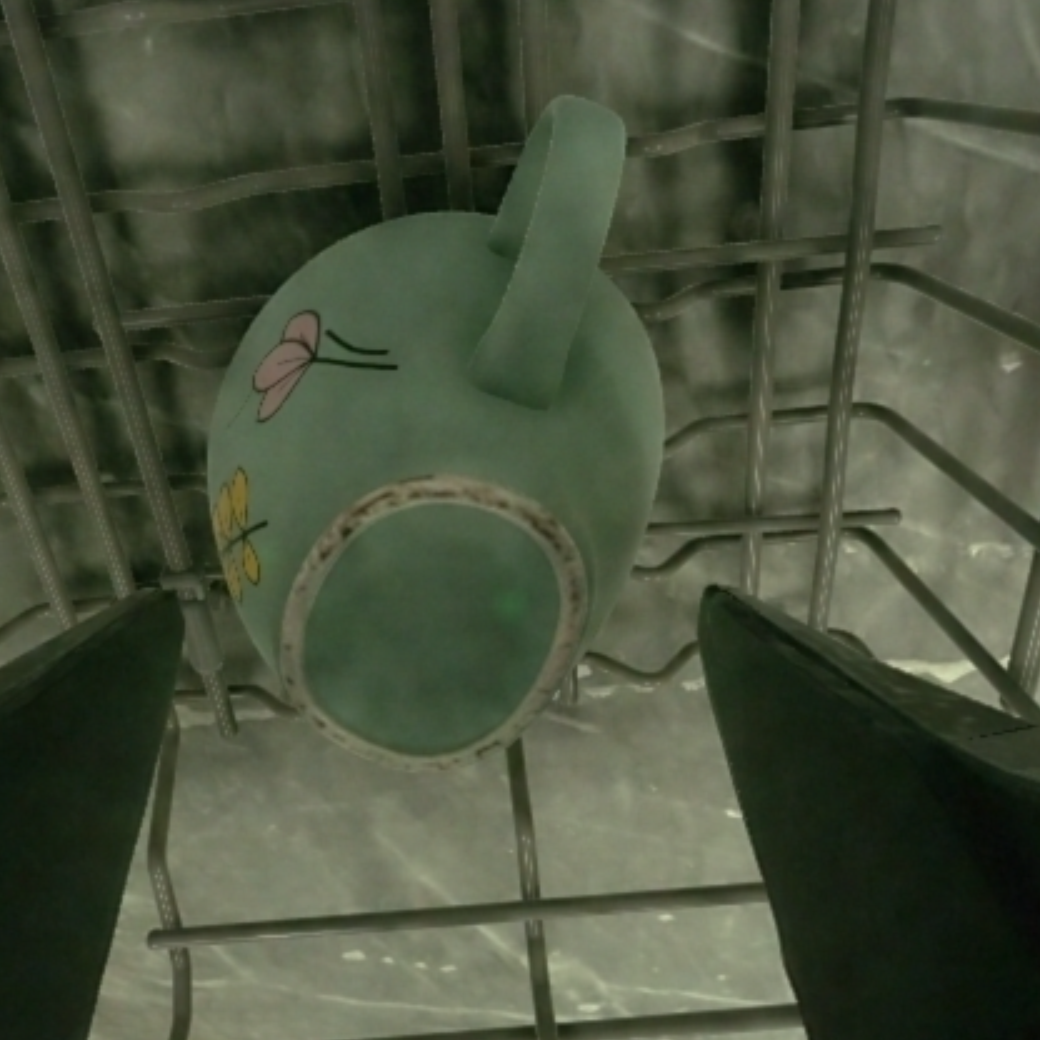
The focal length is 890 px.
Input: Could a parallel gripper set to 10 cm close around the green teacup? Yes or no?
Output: yes
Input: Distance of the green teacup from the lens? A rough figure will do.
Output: 12 cm
